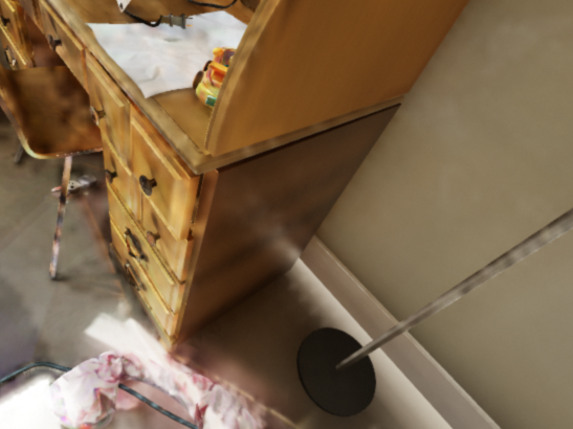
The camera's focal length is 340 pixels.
[request] what is distance of point column 557, row 312 to the camera
Give it in mm. Format: JSON
[reply] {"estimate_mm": 774}
[request] How far is point column 214, row 284 from me, looking through this camera in mm? Format: JSON
[reply] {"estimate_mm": 754}
[request] Give me the depth of point column 202, row 142. Give it in mm. Format: JSON
[reply] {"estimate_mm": 423}
[request] What's the depth to the wooden chair @ column 21, row 94 in mm? Format: JSON
[reply] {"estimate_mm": 821}
[request] Tell me the distance from the camera to the power cord @ column 179, row 21. Give it in mm. Format: JSON
[reply] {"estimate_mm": 582}
